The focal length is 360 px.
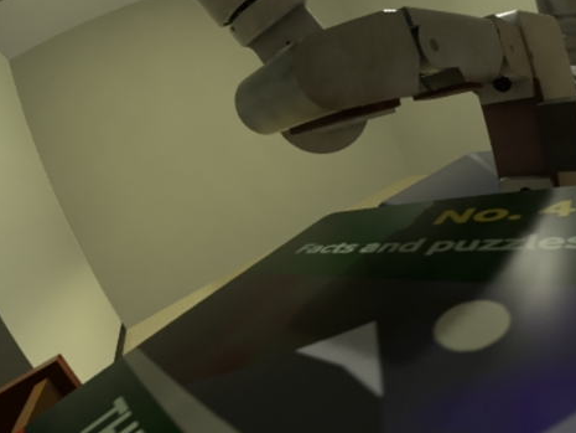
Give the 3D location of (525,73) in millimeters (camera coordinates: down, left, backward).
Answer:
(-81, -127, -156)

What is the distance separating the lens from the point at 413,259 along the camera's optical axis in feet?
0.294

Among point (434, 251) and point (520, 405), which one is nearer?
point (520, 405)

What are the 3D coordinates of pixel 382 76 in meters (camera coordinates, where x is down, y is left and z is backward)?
(-0.040, -0.026, -0.095)

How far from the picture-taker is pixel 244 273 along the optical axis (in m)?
0.138

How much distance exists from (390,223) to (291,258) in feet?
0.125

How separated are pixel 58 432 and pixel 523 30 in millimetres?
270

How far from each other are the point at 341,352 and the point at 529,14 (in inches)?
9.14

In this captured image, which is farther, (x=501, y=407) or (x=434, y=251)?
(x=434, y=251)

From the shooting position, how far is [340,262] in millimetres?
109

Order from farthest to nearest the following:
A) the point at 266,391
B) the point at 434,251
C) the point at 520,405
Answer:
1. the point at 434,251
2. the point at 266,391
3. the point at 520,405

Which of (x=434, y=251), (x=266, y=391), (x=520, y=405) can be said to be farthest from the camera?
(x=434, y=251)

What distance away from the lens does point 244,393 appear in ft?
0.214

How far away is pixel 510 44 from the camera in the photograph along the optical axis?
0.147 meters

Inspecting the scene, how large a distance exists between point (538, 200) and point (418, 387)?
7.4 cm

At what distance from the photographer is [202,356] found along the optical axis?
0.286 ft

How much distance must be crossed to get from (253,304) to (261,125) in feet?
0.175

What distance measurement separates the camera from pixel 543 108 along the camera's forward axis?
6.20 inches

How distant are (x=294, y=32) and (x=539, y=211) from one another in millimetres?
312

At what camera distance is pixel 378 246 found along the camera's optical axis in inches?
4.27

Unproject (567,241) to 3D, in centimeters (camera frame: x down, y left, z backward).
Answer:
(0.4, -6.2, -6.3)

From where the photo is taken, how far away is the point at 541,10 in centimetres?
30.3
